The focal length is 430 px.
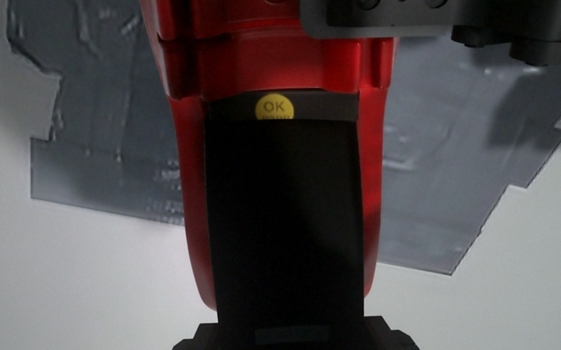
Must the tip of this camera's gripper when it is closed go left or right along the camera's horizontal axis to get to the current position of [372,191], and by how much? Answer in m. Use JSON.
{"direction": "right", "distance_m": 0.031}

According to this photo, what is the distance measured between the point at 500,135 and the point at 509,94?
0.089ft

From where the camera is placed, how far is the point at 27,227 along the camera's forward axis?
0.28m

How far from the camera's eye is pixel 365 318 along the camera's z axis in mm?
142

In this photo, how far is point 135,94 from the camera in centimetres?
24.4

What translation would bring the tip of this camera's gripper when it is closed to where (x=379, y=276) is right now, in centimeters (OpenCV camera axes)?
(7.2, 1.8, 18.3)

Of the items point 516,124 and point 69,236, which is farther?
point 69,236

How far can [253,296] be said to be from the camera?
138mm

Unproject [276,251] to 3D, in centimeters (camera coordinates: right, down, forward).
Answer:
(-0.1, 2.5, 13.9)

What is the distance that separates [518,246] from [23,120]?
13.55 inches

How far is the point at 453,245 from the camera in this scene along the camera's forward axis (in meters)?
0.31

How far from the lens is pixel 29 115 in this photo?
24.7cm

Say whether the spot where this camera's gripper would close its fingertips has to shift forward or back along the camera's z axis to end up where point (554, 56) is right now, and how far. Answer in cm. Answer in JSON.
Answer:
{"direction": "back", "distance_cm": 5.3}

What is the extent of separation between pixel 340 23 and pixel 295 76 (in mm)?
31

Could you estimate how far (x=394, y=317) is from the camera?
0.35 metres

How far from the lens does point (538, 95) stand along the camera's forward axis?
0.26 m

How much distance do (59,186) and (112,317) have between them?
120 mm

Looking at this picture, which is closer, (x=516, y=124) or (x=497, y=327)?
(x=516, y=124)

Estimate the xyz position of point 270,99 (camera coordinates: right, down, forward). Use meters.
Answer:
(-0.003, -0.024, 0.135)

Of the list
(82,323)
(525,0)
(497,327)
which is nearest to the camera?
(525,0)

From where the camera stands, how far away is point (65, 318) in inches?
12.92

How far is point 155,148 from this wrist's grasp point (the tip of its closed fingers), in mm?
162

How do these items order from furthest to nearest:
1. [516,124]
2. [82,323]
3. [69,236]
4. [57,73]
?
[82,323] > [69,236] > [516,124] > [57,73]

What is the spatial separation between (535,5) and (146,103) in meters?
0.21

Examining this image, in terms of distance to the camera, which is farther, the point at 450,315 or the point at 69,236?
the point at 450,315

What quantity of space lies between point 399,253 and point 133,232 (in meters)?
0.19

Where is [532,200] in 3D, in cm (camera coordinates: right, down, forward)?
(17.5, 1.8, 29.8)
